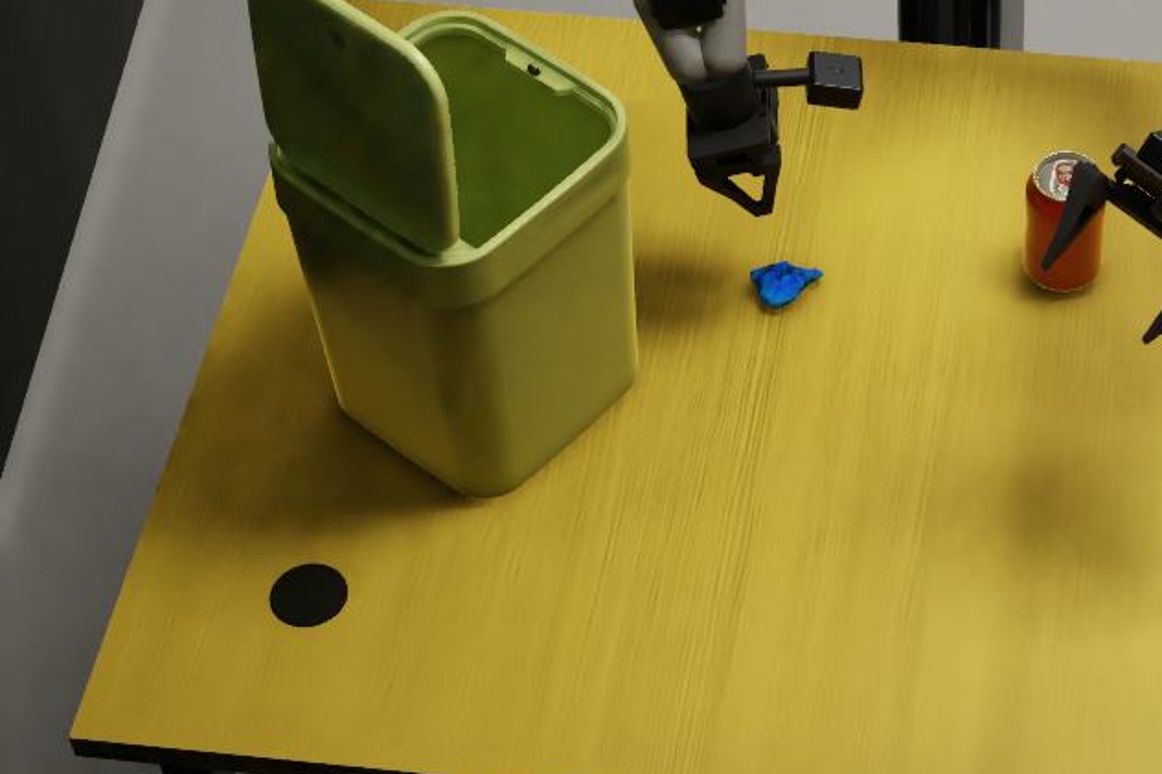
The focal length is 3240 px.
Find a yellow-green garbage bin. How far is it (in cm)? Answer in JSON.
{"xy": [521, 179], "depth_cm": 258.3}
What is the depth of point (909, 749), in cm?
236.6
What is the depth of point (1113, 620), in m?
2.443
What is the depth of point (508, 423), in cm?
246.5
